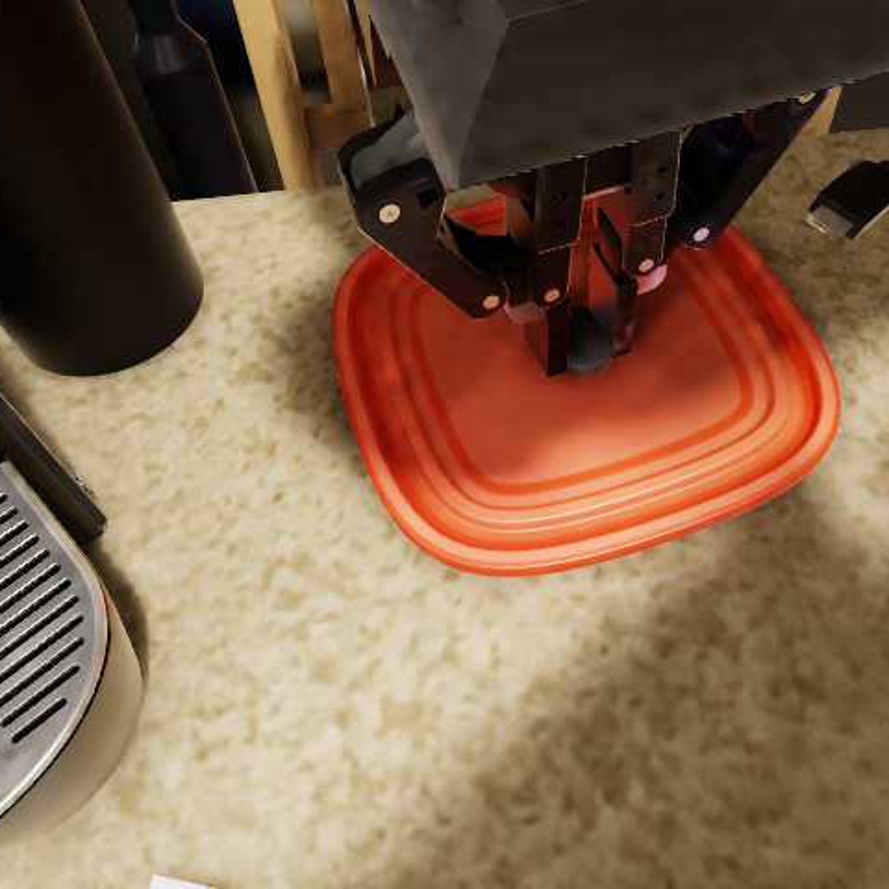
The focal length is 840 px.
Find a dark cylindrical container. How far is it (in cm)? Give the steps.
Position in the image: (213, 169)
Opposite edges: (151, 110), (221, 86)
Size in the image = sqrt((221 - 151)**2 + (110 - 86)**2) = 74 px
Actual size ~ 5.1 cm
Distance from the camera = focal length * actual size / size in the image = 840 * 5.1 / 74 = 57.9 cm
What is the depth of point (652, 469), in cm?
26.7
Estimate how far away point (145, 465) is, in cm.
28.7
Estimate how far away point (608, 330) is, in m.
0.287
